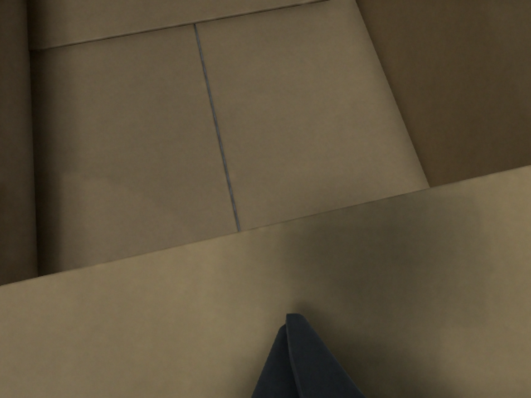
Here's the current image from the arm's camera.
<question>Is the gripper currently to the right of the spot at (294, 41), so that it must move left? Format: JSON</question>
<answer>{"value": false}</answer>
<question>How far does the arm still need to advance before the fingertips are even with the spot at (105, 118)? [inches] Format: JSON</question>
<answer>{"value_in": 9}</answer>
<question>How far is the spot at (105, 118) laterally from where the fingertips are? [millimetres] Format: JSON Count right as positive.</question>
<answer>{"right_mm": -104}</answer>
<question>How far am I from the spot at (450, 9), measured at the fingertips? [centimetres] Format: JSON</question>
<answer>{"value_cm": 19}</answer>
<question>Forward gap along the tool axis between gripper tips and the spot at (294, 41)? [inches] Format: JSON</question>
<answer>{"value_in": 11}</answer>
